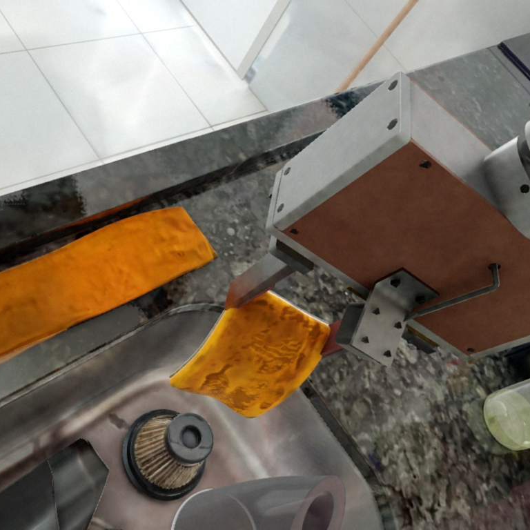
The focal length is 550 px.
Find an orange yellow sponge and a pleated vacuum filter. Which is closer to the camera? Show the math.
Orange yellow sponge: at (232, 366), depth ≈ 36.0 cm
Pleated vacuum filter: at (169, 437), depth ≈ 53.7 cm
Comparison: 36.0 < 53.7
Answer: orange yellow sponge
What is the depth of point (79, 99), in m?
1.853
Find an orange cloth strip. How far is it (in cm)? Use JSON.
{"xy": [46, 292], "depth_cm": 46.2}
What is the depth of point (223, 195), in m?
0.606
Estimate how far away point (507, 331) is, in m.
0.290
